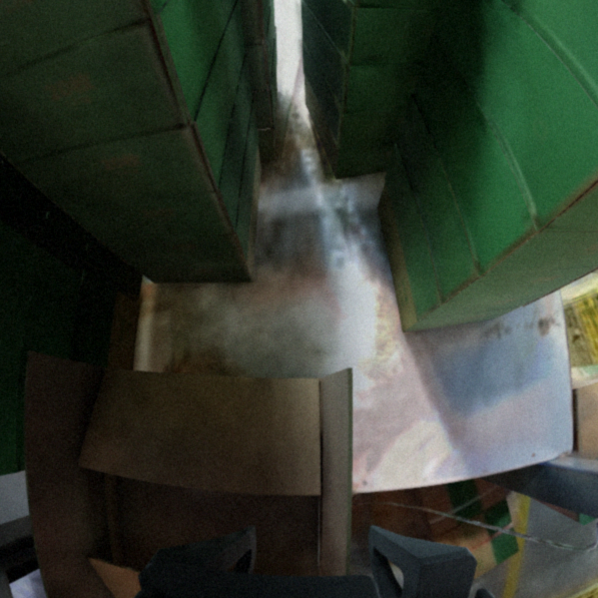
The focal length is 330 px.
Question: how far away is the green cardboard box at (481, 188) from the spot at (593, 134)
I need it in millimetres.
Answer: about 129 mm

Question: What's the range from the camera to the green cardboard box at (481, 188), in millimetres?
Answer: about 238 mm

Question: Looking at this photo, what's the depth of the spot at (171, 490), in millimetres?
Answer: about 238 mm

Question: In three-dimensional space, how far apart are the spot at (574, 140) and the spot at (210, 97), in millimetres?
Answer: about 261 mm

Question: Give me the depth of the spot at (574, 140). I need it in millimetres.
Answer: about 125 mm

